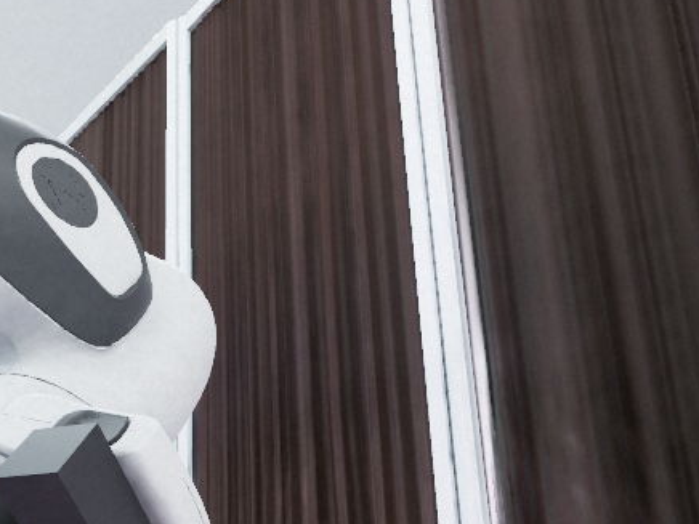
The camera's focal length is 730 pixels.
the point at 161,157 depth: 117.9 centimetres
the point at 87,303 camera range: 30.6 centimetres
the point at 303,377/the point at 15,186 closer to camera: the point at 15,186
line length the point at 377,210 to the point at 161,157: 52.1 centimetres
